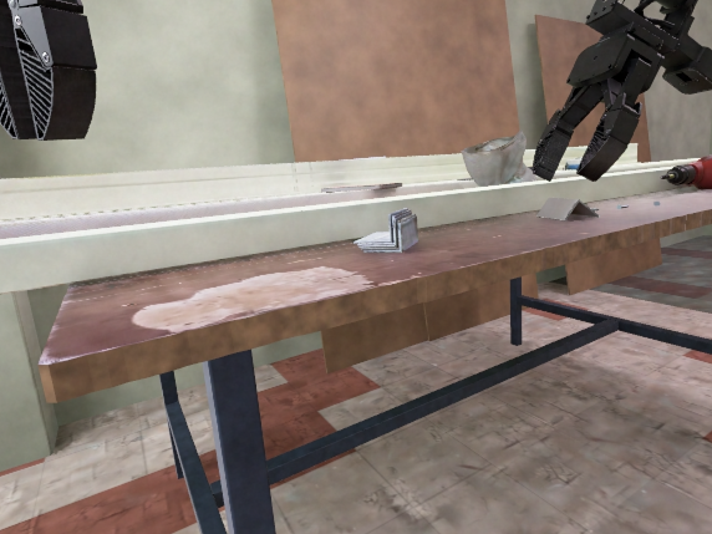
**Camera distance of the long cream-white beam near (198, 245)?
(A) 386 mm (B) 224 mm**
(A)

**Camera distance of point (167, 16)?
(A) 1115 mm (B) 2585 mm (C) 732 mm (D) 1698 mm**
(D)

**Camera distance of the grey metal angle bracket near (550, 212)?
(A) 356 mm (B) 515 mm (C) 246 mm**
(B)

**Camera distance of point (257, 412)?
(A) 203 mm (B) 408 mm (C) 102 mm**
(B)

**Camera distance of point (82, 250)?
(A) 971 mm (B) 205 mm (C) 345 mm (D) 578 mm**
(C)

